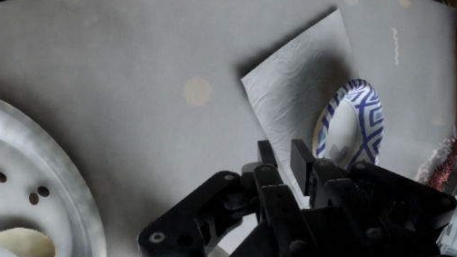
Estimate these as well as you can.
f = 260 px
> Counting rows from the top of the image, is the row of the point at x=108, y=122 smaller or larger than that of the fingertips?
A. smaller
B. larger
A
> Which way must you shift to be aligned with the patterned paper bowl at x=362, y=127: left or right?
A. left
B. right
B
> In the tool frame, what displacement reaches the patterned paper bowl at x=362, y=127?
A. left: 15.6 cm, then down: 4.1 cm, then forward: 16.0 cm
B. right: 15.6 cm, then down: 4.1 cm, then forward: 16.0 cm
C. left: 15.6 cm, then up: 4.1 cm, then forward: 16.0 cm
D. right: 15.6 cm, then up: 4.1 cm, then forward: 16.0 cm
B
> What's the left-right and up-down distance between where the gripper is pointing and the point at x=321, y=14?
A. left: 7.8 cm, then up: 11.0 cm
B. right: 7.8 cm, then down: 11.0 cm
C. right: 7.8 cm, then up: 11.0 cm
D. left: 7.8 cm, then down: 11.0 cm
C
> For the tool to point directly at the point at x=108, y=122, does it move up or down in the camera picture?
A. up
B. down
A
